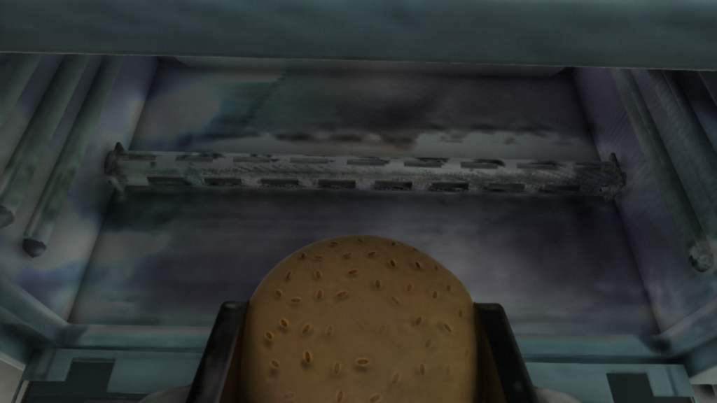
### please estimate depth for the surface at column 397, row 383
Round it.
Close to 11 cm.

### Camera distance of the surface at column 100, row 295? Round it.
20 cm, roughly.

### Range to the surface at column 77, row 150? Round it.
Looks like 20 cm.

### What's the range from the camera to the surface at column 144, row 246? Round it.
Approximately 22 cm.

### How far does the surface at column 418, row 90 lie from the point of view of this shot? Round it.
28 cm, roughly.

### Where along the depth axis is the surface at column 668, row 222, counting from the camera? Round it.
I'd say 20 cm.

